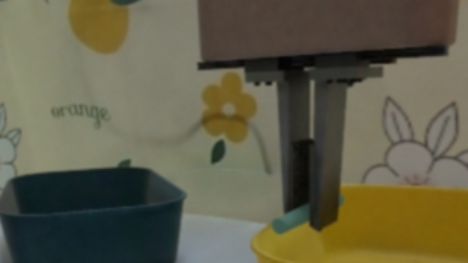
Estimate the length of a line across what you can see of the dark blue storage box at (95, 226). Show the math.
Actual size ≈ 14.3 cm
Edge pixels: (3, 233), (180, 220)
Size in the image = √((180 - 3)² + (233 - 220)²) = 177 px
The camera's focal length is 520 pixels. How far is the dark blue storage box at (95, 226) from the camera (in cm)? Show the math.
Depth = focal length × actual size / size in the image = 520 × 14.3 / 177 = 42.0 cm
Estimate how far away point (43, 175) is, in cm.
61.8
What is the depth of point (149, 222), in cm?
41.9
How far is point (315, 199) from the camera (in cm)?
29.8
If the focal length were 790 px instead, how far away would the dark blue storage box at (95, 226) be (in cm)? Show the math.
Depth = focal length × actual size / size in the image = 790 × 14.3 / 177 = 63.8 cm
